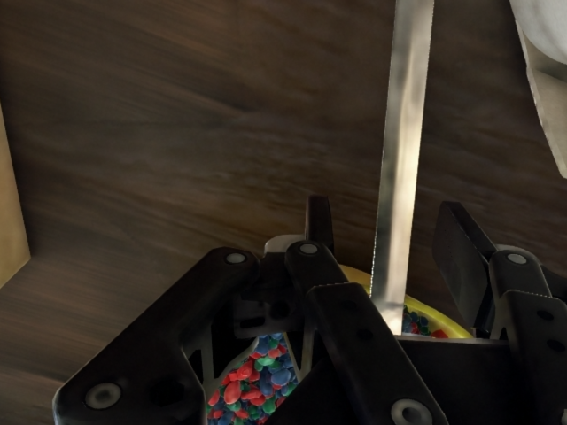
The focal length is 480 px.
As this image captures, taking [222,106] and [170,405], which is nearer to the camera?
[170,405]

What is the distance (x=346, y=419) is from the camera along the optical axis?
77mm

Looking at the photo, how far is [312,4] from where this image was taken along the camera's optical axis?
0.20 metres

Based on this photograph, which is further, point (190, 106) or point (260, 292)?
point (190, 106)

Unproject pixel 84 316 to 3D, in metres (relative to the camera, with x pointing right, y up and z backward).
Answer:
(-0.110, -0.058, -0.267)

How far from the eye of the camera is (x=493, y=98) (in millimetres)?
208

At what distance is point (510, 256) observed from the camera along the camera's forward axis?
122mm

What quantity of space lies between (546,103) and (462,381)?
0.13 metres

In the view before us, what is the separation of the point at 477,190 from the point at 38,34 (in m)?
0.21

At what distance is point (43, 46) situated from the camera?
0.21 m

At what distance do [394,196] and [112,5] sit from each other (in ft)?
0.46

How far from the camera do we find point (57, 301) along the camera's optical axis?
263 mm

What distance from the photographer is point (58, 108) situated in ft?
0.71

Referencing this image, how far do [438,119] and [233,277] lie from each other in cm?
14.3

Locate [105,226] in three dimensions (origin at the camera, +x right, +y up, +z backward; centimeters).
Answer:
(-8.9, -0.7, -24.2)

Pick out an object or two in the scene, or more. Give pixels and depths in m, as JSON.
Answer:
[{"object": "silver ladle", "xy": [398, 245], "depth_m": 0.167}]

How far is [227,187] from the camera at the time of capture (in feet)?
0.76
